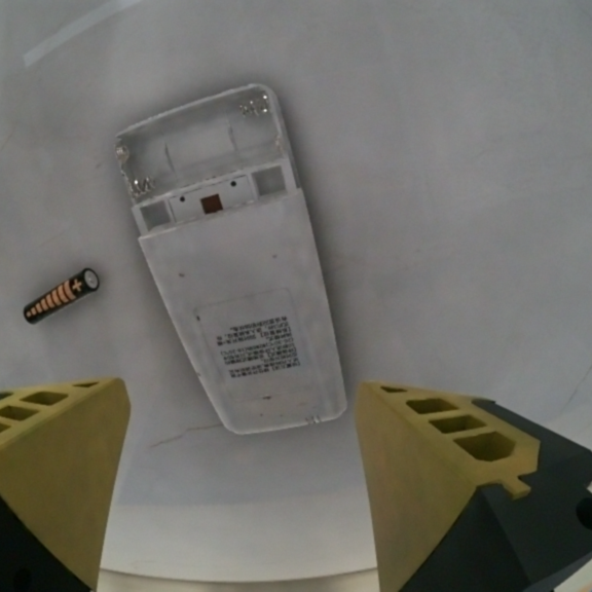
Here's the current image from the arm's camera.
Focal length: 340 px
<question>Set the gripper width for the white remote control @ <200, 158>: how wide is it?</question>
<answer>0.052 metres</answer>
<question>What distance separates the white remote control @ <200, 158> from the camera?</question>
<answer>0.099 metres</answer>
